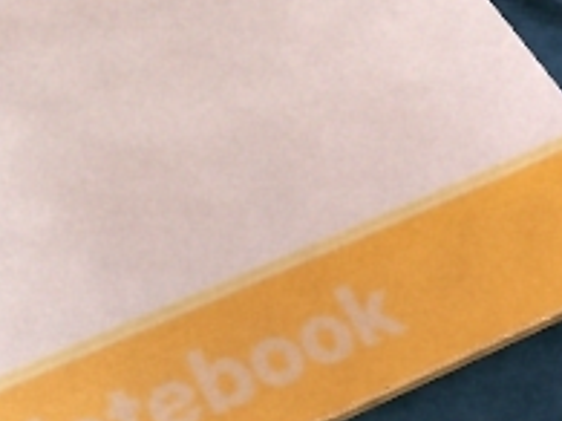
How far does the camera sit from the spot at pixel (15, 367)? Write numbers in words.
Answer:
fifty-two centimetres
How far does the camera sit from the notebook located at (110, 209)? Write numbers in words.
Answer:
fifty-five centimetres
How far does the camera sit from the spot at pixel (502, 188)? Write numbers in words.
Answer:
fifty-seven centimetres
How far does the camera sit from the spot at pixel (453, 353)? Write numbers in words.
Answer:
fifty-three centimetres
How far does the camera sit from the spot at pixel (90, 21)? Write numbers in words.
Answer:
fifty-nine centimetres
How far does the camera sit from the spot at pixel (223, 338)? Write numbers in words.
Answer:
fifty-three centimetres
